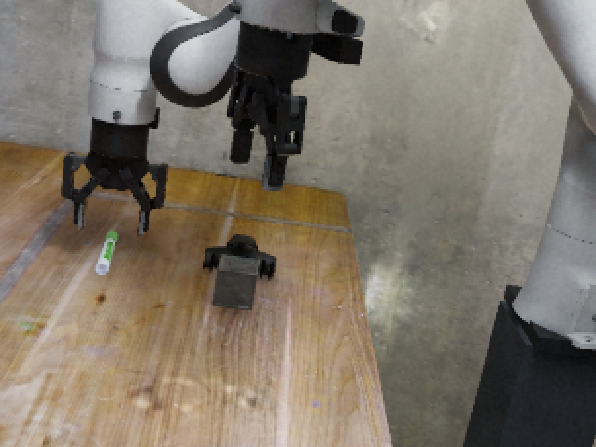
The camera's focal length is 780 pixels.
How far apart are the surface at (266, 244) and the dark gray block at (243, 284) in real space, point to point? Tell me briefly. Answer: That's roughly 0.24 m.
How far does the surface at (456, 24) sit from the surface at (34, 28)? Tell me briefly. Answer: It's about 0.82 m.
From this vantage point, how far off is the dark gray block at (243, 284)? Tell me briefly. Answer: Looks like 1.04 m.
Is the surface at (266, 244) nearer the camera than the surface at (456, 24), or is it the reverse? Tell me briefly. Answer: The surface at (266, 244) is in front.
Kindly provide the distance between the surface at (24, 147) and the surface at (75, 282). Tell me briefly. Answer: 0.60 m
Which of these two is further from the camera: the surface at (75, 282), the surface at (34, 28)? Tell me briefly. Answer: The surface at (34, 28) is deeper.
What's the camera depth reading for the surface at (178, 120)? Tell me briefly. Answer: The surface at (178, 120) sits about 1.57 m away.
